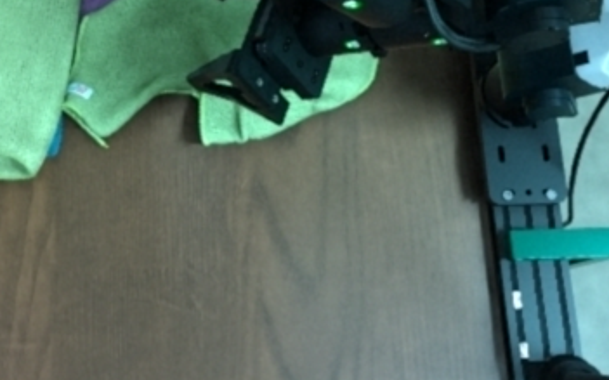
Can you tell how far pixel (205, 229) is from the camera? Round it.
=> approximately 29 in
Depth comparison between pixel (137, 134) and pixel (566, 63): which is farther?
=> pixel (137, 134)
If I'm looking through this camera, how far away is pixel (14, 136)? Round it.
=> approximately 27 in
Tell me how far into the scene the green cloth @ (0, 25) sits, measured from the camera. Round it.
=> approximately 28 in
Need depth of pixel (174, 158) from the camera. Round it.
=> approximately 29 in
